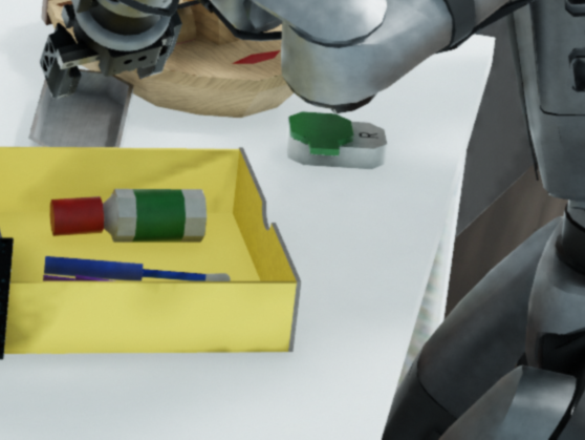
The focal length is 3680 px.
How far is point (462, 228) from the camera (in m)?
3.347
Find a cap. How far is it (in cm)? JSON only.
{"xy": [85, 216], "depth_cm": 236.7}
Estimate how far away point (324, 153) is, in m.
2.522
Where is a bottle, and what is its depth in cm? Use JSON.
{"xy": [179, 215], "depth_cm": 237.9}
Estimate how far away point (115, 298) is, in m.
2.237
